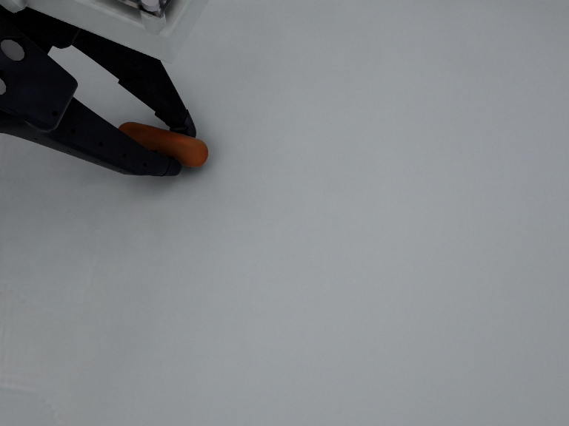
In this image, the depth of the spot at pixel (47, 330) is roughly fourteen centimetres.
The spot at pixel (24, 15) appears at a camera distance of seven centimetres.
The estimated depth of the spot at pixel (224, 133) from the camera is sixteen centimetres.
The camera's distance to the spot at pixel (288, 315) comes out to fourteen centimetres.
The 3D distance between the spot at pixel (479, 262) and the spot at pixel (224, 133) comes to fifteen centimetres.
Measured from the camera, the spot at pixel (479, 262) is fifteen centimetres away.
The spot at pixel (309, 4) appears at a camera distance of eighteen centimetres.
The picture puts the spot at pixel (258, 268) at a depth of fourteen centimetres.
